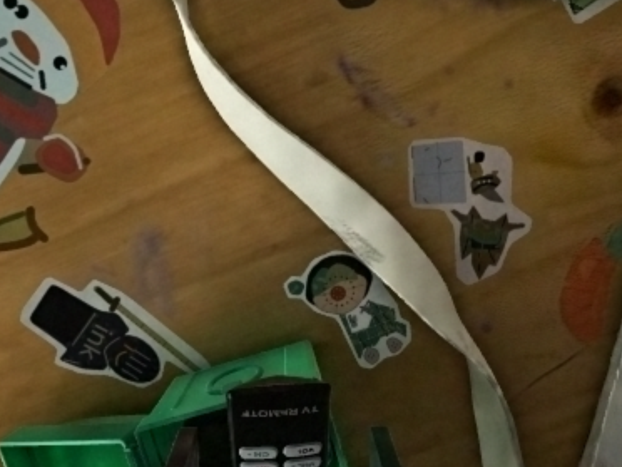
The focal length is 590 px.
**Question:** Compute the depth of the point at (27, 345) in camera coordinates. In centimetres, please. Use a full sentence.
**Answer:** The camera sees the point at (27, 345) at a depth of 28.2cm.

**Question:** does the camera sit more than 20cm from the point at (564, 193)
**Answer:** yes

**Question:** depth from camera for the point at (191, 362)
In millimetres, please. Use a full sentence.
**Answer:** The point at (191, 362) is at a depth of 287mm.

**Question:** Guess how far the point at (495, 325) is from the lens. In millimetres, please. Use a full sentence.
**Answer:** The point at (495, 325) has a depth from the camera of 290mm.

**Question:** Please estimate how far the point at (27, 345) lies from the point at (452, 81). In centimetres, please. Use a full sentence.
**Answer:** Between the point at (27, 345) and the point at (452, 81), the distance is 23.8cm.

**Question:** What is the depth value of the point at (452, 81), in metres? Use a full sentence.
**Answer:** In this image, the depth of the point at (452, 81) is roughly 0.269m.

